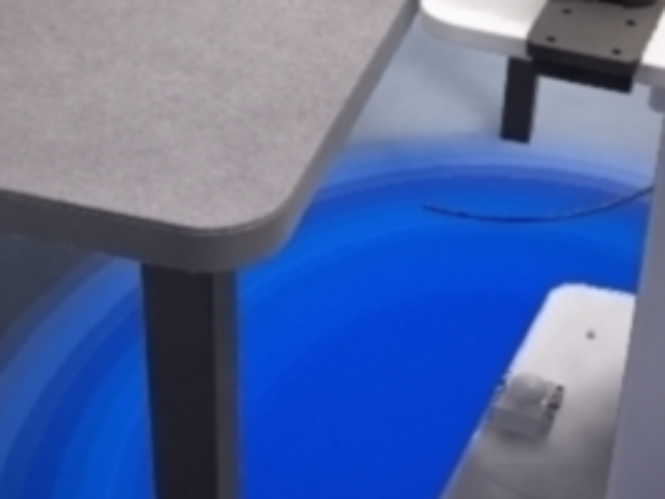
How far is the spot at (237, 435) from where the picture was taken? I need it in centimeters. Number only.
96.6
The spot at (99, 28) and the spot at (166, 209): which one is nearer to the camera?
spot at (166, 209)
What distance separates the spot at (124, 159) from the camera? I need it in centimeters. Number only.
81.6
How far do you reckon the spot at (314, 154) is from the spot at (249, 254)? I need it in centimeters. Number only.
7.8
Tell me the distance from the viewpoint to the spot at (249, 254). I need it in centimeters. Number only.
78.4
Less than 170 centimetres from the camera: is that where the spot at (314, 154) is? (yes/no)
yes
